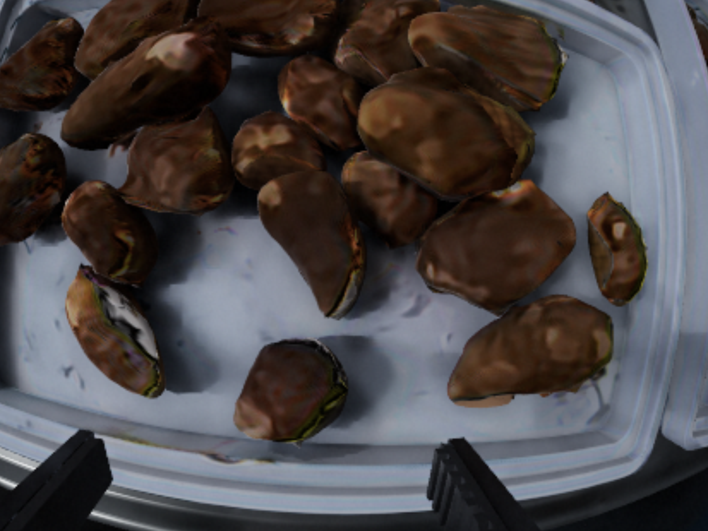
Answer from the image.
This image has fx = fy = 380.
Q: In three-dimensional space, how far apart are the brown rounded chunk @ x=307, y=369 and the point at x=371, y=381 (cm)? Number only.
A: 4.8
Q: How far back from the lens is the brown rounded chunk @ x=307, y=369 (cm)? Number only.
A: 15.2
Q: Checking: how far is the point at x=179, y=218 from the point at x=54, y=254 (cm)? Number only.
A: 8.1
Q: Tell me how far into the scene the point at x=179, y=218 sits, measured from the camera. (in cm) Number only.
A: 17.6
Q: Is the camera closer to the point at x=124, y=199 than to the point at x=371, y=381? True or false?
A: true
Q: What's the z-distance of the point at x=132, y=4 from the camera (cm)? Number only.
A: 13.4
